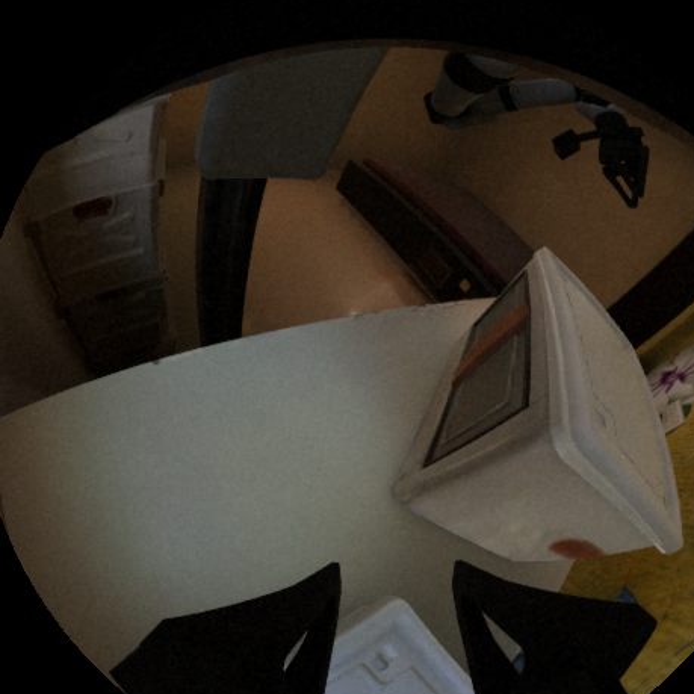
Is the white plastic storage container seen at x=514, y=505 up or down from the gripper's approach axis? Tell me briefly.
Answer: Go down.
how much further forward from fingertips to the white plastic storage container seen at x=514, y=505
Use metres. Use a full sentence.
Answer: Moving straight along its axis, the tool tip reaches the level of the white plastic storage container seen at x=514, y=505 after 0.153 metres.
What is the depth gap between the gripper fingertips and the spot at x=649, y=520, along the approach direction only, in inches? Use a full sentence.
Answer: The spot at x=649, y=520 lies ahead of the gripper tips, along the gripper axis, by 2.6 inches.
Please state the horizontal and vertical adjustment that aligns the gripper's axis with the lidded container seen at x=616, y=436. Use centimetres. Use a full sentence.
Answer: It's 20.2 centimetres to the right and 2.7 centimetres up in the gripper's frame.
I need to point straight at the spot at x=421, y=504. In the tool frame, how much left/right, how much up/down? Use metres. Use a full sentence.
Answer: The gripper should go 0.039 metres to the right and 0.079 metres down.
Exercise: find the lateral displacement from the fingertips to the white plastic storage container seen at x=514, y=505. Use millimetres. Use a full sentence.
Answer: The lateral shift required before the jaws line up with the white plastic storage container seen at x=514, y=505 is 123 millimetres to the right.
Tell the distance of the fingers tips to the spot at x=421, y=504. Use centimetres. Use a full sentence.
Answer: The straight-line distance between the gripper tips and the spot at x=421, y=504 is 26.0 centimetres.
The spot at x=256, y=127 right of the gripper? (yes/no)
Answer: no
